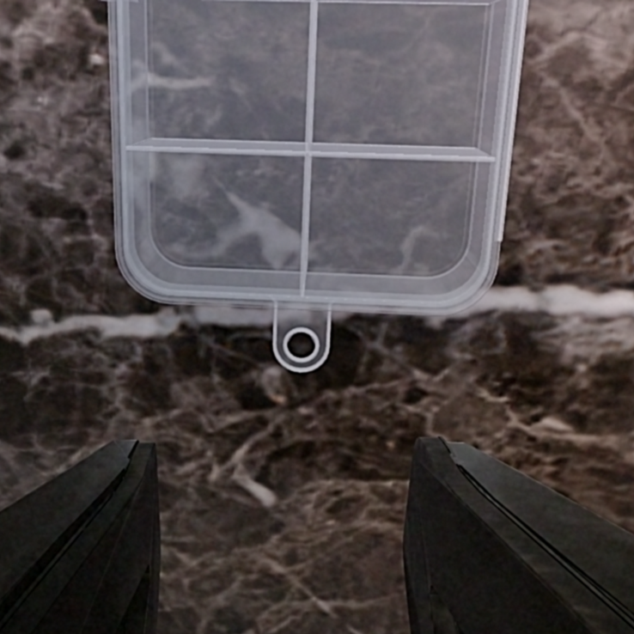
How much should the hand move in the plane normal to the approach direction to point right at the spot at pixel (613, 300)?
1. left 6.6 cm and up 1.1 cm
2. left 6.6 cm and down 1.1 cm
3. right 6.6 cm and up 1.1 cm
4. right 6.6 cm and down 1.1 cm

4

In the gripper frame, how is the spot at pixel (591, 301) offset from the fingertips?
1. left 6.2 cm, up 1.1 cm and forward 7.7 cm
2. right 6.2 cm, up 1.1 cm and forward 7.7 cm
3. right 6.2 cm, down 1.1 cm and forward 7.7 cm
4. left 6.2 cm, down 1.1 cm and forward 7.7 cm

3

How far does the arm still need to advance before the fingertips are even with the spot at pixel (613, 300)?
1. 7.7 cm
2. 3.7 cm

1

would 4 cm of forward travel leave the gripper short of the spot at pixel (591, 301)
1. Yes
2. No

1

